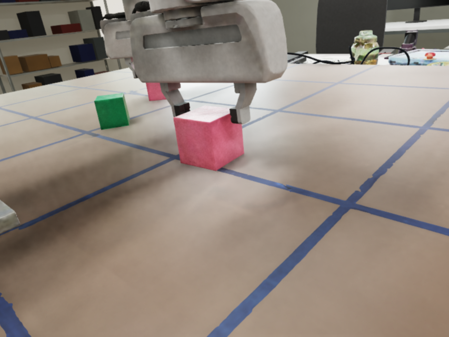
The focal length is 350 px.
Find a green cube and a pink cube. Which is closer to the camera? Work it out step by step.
Green cube: at (109, 110), depth ≈ 60.9 cm
Pink cube: at (207, 128), depth ≈ 38.8 cm
Comparison: 38.8 < 60.9
Answer: pink cube
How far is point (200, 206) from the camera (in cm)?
33.7
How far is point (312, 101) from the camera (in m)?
0.655
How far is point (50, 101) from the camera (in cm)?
91.6
